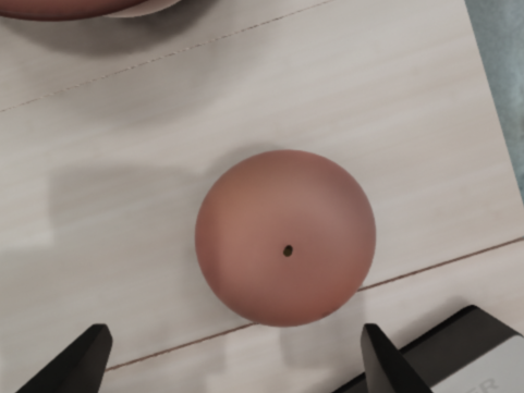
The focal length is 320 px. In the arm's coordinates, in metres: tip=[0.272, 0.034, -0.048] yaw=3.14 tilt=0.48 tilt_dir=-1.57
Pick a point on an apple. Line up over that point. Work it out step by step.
Apple: pixel (299, 233)
Spot straight below the gripper: (240, 316)
Error right in the image ≈ 0.021 m
Error up in the image ≈ 0.035 m
Image right, in the arm's axes = (cos(yaw), sin(yaw)) = (cos(3.14), sin(3.14)) = (-1.000, 0.002)
Image up, in the arm's axes = (-sin(yaw), cos(yaw)) = (-0.002, -1.000)
Move = error right × image right + error up × image up = 0.021 × (-1.000, 0.002) + 0.035 × (-0.002, -1.000) = (-0.021, -0.035) m
Goal = tip + move = (0.272, 0.034) + (-0.021, -0.035) = (0.251, -0.001) m
Distance to move = √((-0.021)² + (-0.035)²) = 0.041 m
Already lined up (within 0.02 m)? 0.041 ≥ 0.02, so no
